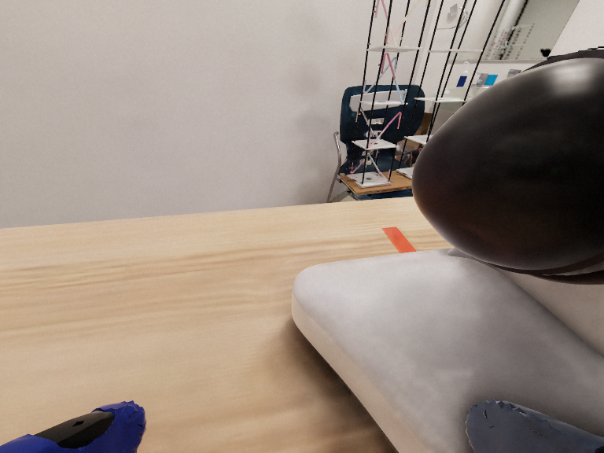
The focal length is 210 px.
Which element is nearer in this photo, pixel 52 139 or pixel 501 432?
pixel 501 432

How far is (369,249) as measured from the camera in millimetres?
210

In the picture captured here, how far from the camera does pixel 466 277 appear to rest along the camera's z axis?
106mm

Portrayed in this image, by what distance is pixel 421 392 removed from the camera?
80 millimetres

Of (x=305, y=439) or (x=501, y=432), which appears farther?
(x=305, y=439)

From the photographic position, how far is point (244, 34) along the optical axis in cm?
66.6

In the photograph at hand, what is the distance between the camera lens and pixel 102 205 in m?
0.57

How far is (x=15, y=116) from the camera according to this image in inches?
16.20

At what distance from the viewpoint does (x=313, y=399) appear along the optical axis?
0.378 feet

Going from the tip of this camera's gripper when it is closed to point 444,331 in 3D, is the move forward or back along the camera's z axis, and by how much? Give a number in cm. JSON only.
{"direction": "forward", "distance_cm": 2.0}

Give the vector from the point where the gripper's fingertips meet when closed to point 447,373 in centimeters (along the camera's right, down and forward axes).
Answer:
(5.5, -0.2, 1.0)

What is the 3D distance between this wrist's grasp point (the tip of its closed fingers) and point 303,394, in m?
0.06

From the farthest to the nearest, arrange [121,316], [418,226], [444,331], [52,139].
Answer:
[52,139]
[418,226]
[121,316]
[444,331]

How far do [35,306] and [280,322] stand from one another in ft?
0.62

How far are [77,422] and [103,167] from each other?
70.3 centimetres

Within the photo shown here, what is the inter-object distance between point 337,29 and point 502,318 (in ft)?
4.21

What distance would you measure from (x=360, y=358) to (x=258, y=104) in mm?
905

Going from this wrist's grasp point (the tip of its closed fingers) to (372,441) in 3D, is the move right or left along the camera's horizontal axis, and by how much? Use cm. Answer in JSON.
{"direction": "right", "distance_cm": 3.3}

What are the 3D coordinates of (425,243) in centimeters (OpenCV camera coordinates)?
(12.9, 1.8, 21.8)

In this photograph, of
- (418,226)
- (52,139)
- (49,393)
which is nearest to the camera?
(49,393)

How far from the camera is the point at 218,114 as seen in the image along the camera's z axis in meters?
0.70

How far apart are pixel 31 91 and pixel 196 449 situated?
0.69 m

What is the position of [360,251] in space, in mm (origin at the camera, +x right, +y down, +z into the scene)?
(59, 25, 208)

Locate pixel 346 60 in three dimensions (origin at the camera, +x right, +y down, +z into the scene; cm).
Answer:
(23.1, -86.6, 108.0)

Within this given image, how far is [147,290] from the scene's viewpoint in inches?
6.75

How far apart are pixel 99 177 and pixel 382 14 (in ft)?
5.12

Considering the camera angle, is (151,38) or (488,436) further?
(151,38)
